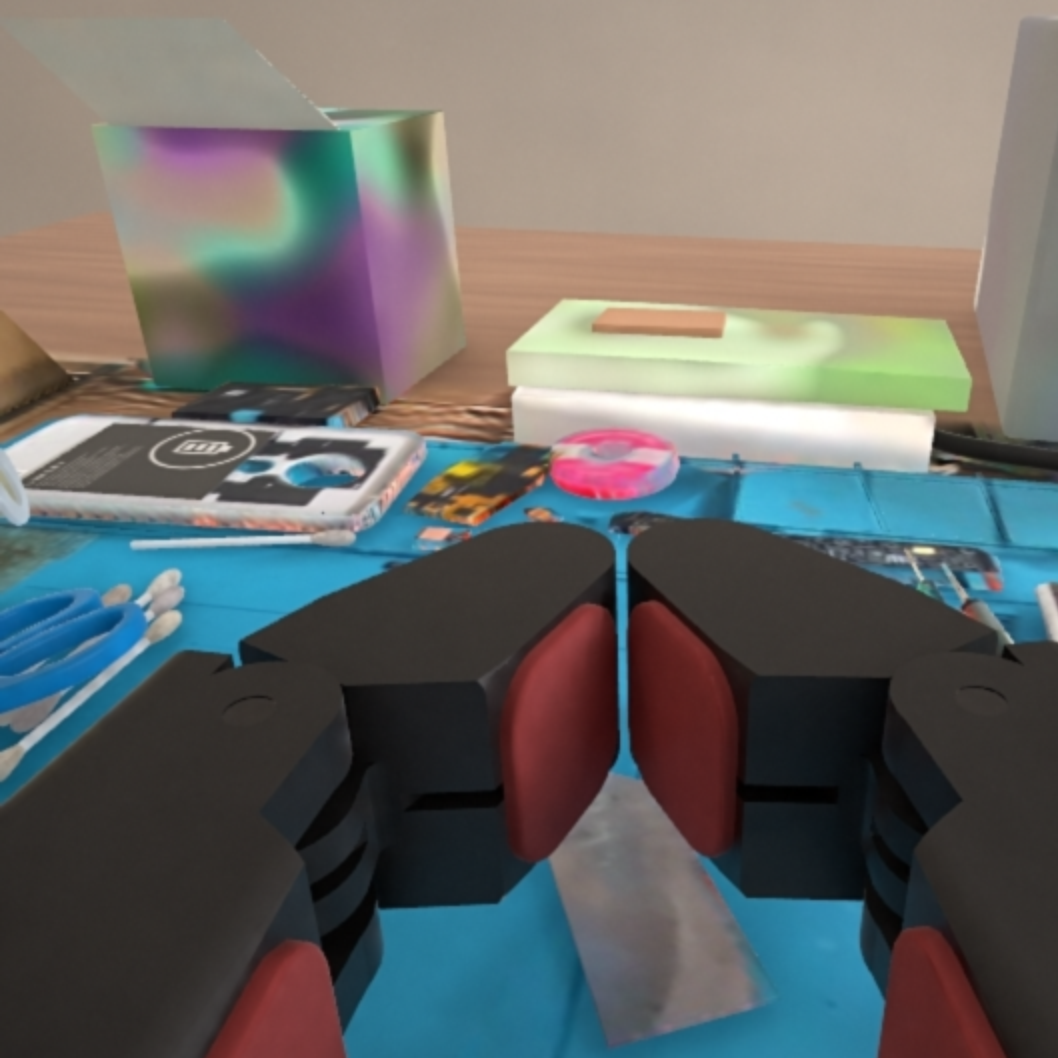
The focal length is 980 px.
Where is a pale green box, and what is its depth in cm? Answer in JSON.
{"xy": [849, 351], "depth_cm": 38.0}
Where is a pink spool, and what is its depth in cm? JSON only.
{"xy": [591, 465], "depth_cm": 34.4}
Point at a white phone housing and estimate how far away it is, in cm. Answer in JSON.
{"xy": [147, 485], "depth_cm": 33.2}
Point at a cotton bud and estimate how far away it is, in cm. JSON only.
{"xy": [11, 761], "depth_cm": 21.7}
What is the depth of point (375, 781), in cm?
12.7
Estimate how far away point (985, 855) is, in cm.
9.2
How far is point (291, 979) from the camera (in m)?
0.087
